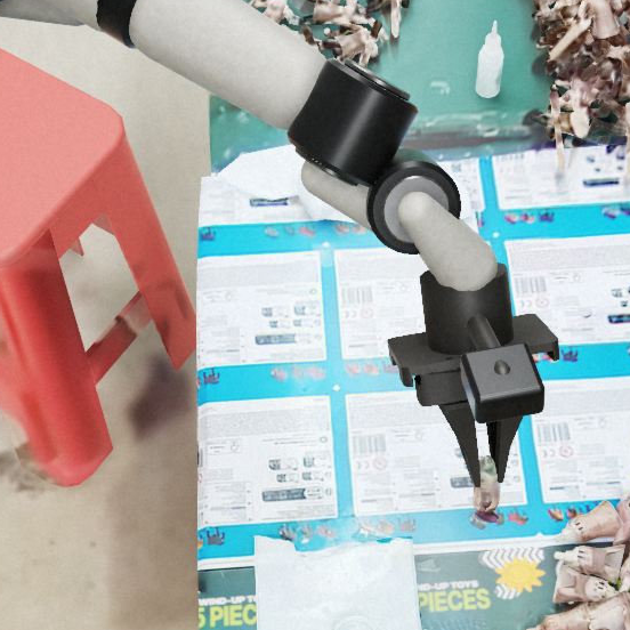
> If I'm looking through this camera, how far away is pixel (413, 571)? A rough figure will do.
106 cm
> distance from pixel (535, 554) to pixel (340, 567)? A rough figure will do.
15 cm
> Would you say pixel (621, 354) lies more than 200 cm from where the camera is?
no
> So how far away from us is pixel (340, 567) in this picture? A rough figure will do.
107 cm
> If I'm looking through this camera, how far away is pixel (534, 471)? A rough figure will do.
111 cm
